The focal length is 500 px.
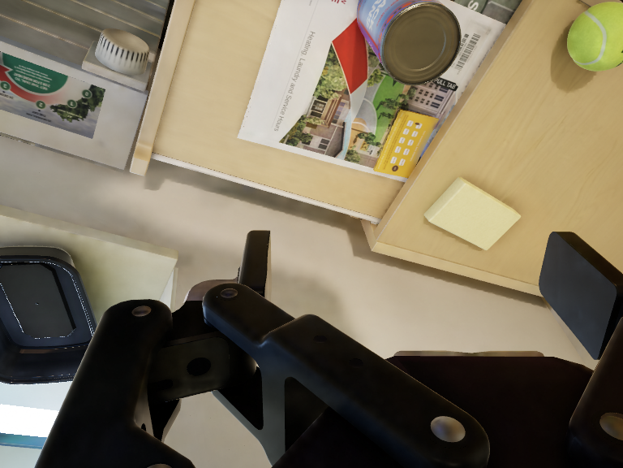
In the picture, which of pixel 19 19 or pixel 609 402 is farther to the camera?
pixel 19 19

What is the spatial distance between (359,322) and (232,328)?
2.075 ft

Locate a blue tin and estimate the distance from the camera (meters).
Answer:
[423,57], 0.460 meters

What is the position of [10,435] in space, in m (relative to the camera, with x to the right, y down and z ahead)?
(-0.442, 0.294, 0.733)

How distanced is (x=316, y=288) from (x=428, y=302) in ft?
0.74

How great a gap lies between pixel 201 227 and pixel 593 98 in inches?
20.88

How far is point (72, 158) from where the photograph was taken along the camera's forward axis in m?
0.69

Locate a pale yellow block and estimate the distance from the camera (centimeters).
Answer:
(483, 229), 68.5 centimeters

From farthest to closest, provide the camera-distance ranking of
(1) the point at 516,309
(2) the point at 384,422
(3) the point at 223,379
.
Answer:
(1) the point at 516,309
(3) the point at 223,379
(2) the point at 384,422

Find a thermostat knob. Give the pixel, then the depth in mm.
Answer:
(115, 55), 625 mm

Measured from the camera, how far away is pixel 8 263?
1.895ft

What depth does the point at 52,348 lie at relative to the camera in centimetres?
68.1

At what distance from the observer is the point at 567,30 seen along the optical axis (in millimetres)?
544

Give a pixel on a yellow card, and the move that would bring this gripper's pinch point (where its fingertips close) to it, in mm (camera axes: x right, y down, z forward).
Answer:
[420, 127], offset (106, -136, 456)

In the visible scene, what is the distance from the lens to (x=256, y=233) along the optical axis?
14.9 centimetres

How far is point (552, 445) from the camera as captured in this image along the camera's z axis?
0.250 feet

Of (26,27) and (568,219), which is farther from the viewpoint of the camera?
(568,219)

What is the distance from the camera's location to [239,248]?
0.72 metres

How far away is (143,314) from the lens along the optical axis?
0.10m

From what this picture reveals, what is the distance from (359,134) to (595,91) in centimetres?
28.3

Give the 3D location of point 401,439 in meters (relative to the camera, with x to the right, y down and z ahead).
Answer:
(0.013, 0.029, 0.071)
